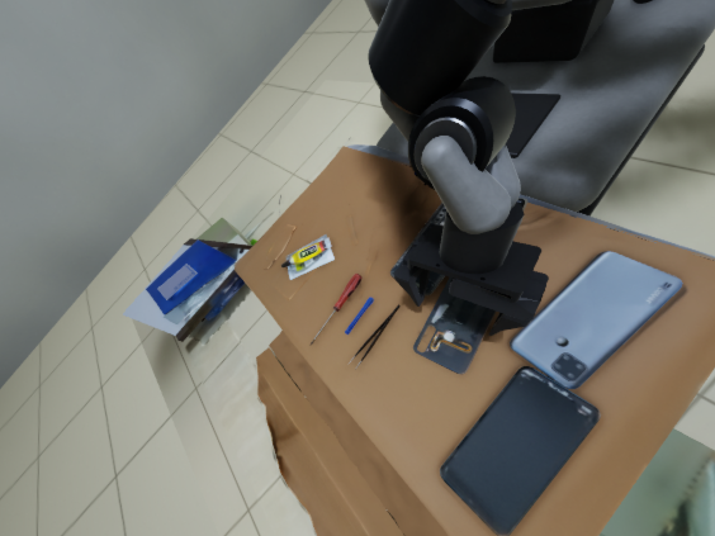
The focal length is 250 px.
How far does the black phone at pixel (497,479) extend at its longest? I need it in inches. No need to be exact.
6 inches.
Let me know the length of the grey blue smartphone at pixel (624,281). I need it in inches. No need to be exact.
6 inches.
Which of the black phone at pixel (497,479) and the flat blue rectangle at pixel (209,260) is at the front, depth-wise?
The black phone.
